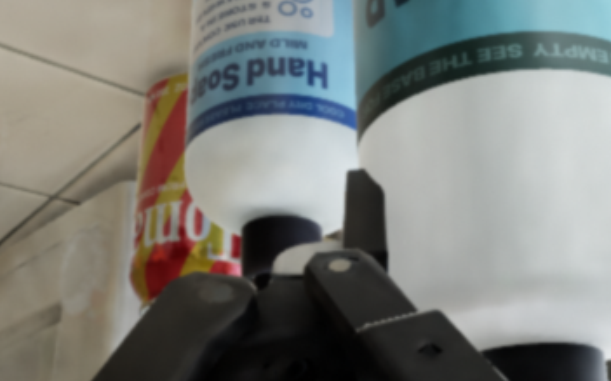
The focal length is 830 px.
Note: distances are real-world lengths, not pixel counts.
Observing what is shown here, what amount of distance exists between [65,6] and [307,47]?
0.154m

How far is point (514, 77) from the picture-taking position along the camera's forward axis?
0.472ft

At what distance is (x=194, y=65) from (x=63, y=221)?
0.919ft

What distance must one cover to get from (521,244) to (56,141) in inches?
15.98

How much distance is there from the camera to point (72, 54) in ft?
1.356

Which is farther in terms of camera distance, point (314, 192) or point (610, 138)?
point (314, 192)

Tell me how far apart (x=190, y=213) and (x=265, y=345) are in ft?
0.882

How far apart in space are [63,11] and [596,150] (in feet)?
0.984

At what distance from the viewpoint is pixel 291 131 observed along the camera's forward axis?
26.1cm

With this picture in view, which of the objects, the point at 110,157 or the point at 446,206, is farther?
the point at 110,157

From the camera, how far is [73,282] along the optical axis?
0.509 m

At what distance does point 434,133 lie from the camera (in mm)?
146

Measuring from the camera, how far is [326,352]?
12.3 cm

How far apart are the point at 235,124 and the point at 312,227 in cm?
4.2

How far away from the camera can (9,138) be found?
0.490 metres

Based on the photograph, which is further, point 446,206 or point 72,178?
point 72,178

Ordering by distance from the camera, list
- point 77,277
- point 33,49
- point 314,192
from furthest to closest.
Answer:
1. point 77,277
2. point 33,49
3. point 314,192

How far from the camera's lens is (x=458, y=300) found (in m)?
0.134

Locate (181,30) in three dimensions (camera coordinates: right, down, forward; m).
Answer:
(-0.058, -0.075, 0.396)

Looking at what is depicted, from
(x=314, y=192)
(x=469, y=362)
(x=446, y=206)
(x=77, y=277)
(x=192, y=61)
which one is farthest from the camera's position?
(x=77, y=277)

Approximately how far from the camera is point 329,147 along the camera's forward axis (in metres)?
0.264

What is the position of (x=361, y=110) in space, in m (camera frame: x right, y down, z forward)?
(0.011, -0.016, 0.169)

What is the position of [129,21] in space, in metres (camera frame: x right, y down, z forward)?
(-0.081, -0.078, 0.390)
